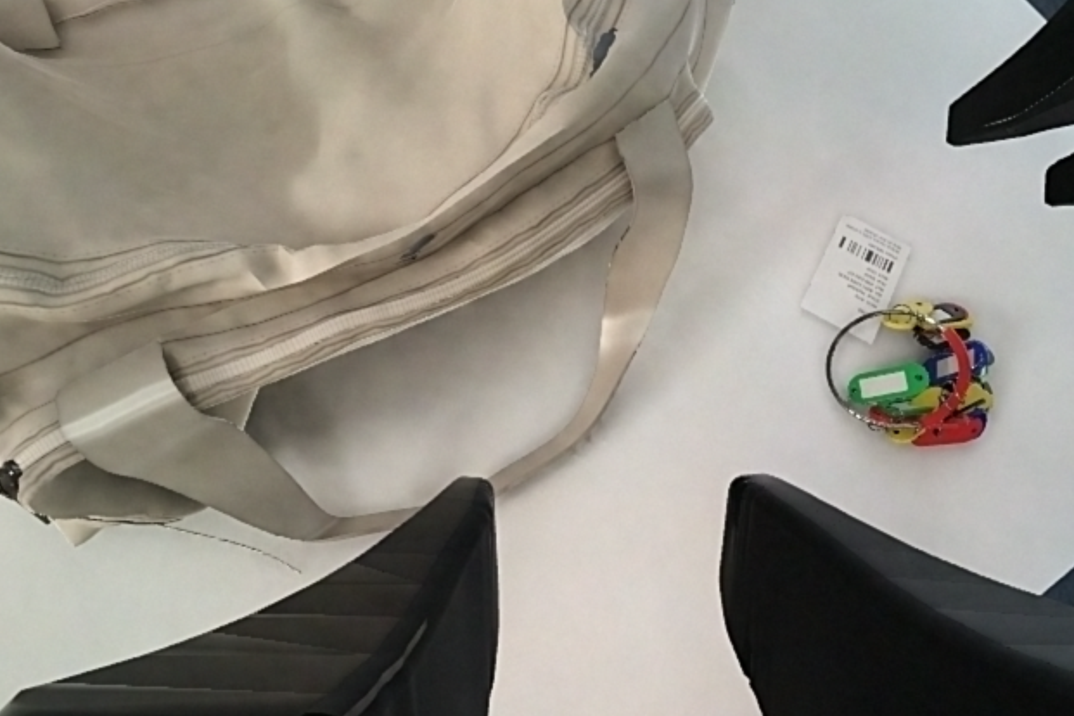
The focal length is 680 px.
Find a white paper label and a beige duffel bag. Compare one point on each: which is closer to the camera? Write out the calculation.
White paper label: at (874, 260), depth: about 48.2 cm
Beige duffel bag: at (215, 170), depth: about 30.4 cm
Compare the depths: 30.4 < 48.2
Closer: beige duffel bag
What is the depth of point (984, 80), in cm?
25.4
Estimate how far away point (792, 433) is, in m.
0.432
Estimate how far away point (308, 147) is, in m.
0.322
